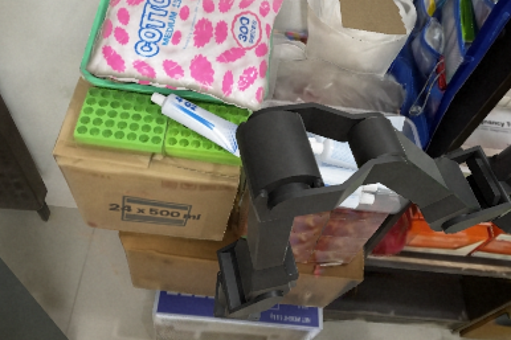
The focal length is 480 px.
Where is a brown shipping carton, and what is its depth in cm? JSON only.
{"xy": [188, 205], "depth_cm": 88.0}
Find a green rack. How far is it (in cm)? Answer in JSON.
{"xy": [98, 130], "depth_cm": 77.3}
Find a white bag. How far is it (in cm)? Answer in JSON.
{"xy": [364, 44], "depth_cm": 78.6}
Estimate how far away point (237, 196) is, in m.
1.100
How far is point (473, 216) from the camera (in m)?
0.505
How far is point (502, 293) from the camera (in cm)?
138.5
